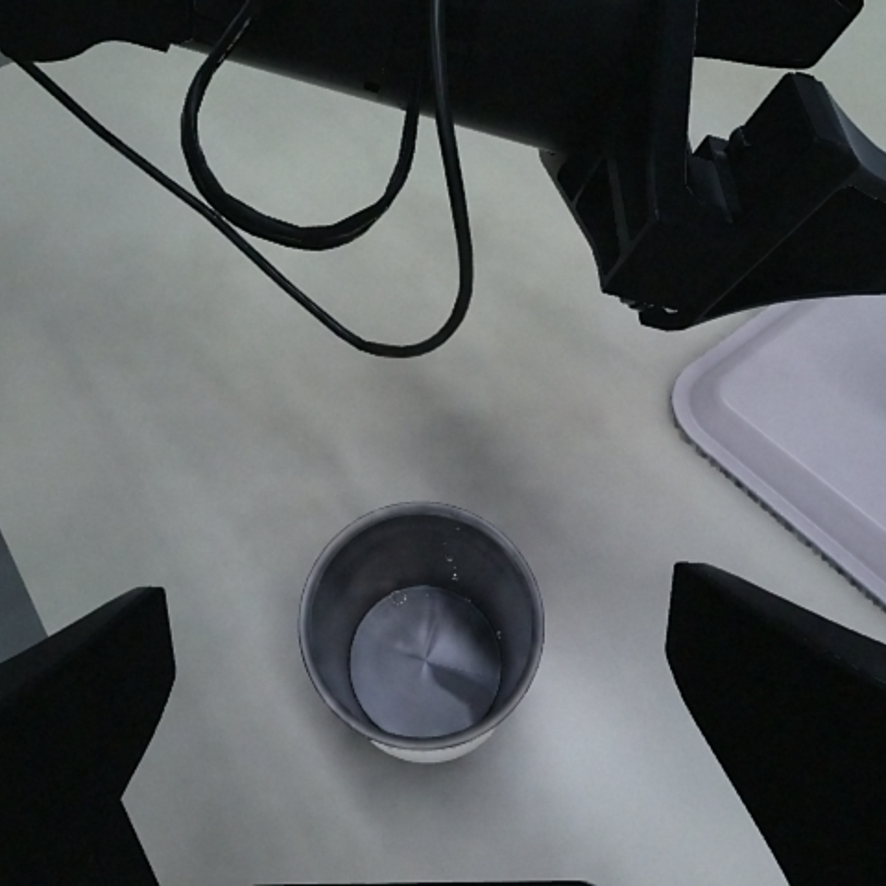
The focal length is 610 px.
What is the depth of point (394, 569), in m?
0.232
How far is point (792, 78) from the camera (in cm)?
11.3
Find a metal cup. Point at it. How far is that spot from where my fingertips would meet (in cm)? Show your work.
Where the fingertips would meet: pixel (416, 617), depth ≈ 12.0 cm
Metal cup: pixel (405, 576), depth ≈ 24.0 cm
Ahead = object depth - fingertip depth = 24.0 - 12.0 = 12.0 cm
Right of the fingertips ≈ 0.1 cm
Down from the fingertips ≈ 1.9 cm
Straight-line distance = √(ahead² + right² + down²) = √(12.0² + 0.1² + 1.9²) = 12.1 cm
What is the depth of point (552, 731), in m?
0.227
